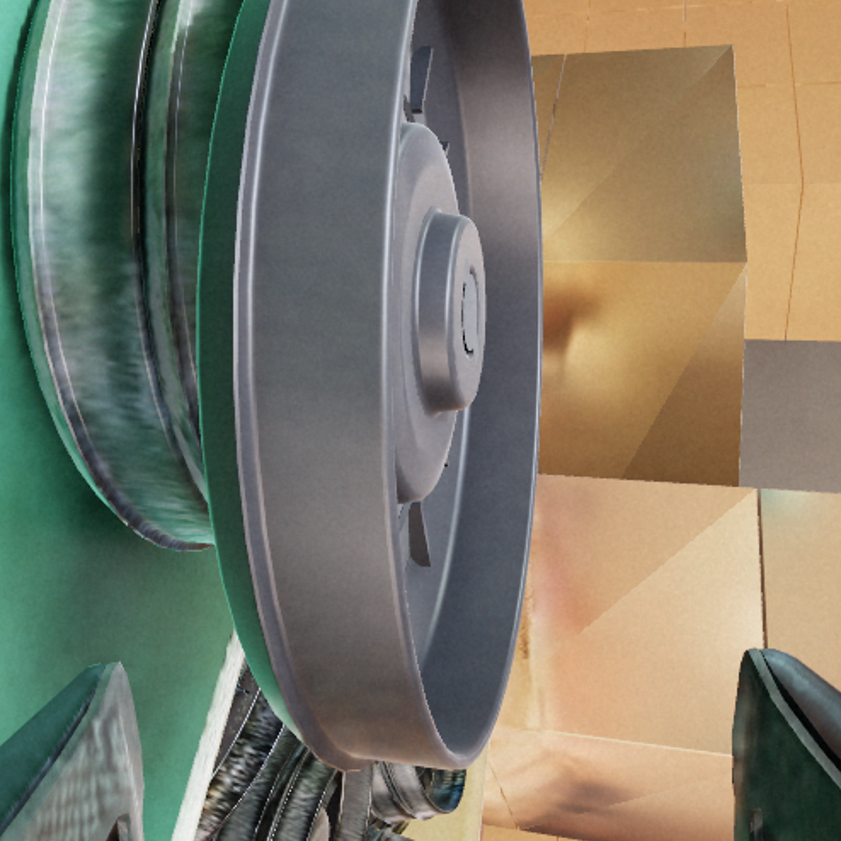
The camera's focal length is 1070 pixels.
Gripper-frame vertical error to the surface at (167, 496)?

down: 0.032 m

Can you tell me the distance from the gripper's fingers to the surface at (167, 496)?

around 0.093 m

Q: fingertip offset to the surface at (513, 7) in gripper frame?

right: 0.021 m, up: 0.038 m and forward: 0.139 m

